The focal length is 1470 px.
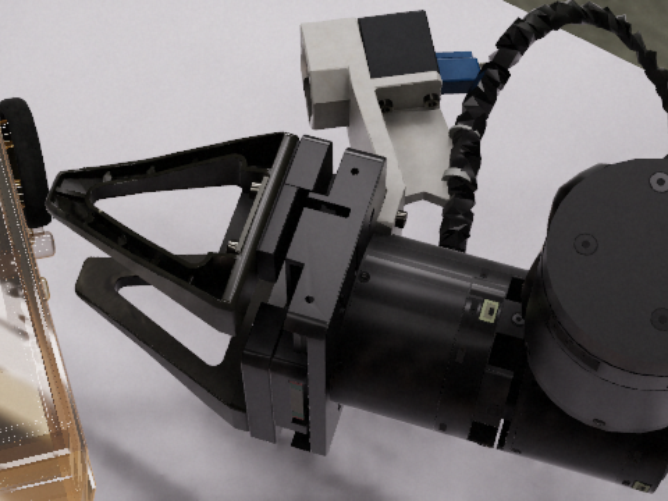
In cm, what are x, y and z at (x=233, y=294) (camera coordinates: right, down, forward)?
(-2.9, 1.3, 41.9)

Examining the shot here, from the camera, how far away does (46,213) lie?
490mm

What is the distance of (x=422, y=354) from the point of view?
17.29 inches

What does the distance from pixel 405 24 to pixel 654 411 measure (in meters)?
0.18

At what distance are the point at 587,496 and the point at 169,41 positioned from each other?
268mm

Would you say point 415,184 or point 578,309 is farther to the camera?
point 415,184

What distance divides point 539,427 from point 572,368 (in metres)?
0.06

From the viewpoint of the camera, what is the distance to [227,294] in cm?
41.9

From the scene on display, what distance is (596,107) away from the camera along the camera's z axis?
2.180ft

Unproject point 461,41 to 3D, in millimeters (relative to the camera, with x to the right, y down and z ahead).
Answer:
(58, -96, 674)

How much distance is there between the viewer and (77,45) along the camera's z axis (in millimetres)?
642

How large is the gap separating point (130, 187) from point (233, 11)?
8.96 inches

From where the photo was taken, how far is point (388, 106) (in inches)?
19.52

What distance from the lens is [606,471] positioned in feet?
1.46

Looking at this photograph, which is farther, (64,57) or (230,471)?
(64,57)

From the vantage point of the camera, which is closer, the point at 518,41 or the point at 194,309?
the point at 194,309

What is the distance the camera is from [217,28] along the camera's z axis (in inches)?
25.91

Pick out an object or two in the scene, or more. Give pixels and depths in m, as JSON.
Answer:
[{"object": "black ring", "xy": [38, 192], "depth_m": 0.483}]
